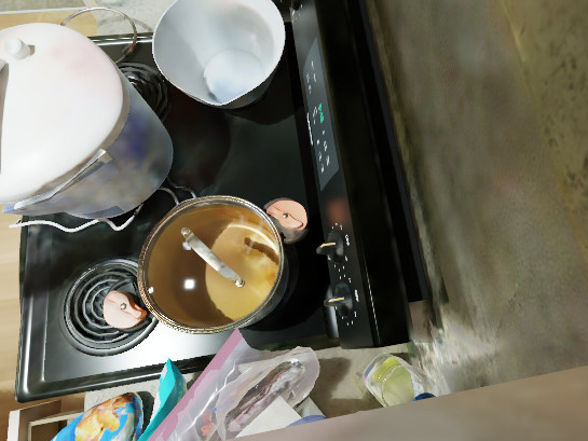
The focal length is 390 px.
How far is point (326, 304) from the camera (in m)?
0.543
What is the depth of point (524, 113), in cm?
29.4
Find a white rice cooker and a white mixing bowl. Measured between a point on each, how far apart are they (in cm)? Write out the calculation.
White rice cooker: pixel (50, 87), depth ≈ 55.7 cm
White mixing bowl: pixel (228, 60), depth ≈ 89.0 cm
Offset in the image plane ≈ 22.4 cm
Depth offset = 89.0 − 55.7 = 33.3 cm
Total distance = √(offset in the image plane² + depth offset²) = √(22.4² + 33.3²) = 40.1 cm
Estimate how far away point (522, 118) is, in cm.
29.8
